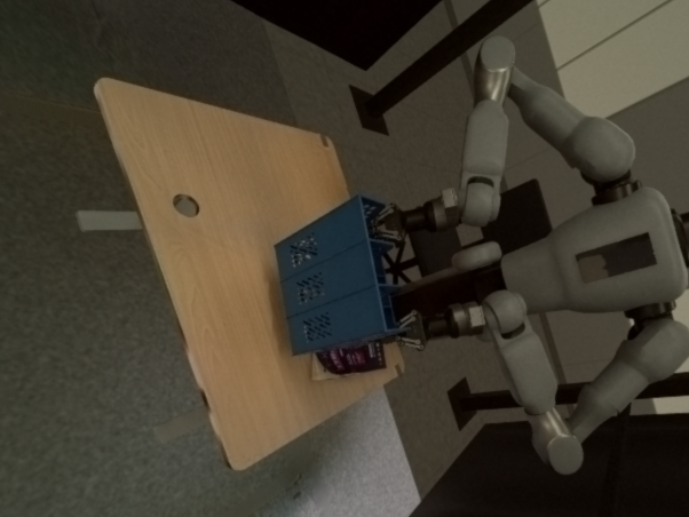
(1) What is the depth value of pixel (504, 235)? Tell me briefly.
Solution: 1803 millimeters or so.
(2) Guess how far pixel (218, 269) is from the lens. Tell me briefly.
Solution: Roughly 829 millimeters.
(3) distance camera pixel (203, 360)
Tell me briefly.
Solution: Roughly 738 millimeters from the viewpoint.
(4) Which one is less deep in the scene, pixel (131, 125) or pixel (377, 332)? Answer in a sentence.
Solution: It's pixel (377, 332).
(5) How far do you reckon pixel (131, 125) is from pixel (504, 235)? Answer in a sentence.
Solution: The distance is about 1590 millimeters.
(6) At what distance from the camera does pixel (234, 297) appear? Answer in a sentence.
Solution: I'd say 827 millimeters.
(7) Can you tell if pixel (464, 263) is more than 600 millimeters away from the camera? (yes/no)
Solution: Yes.
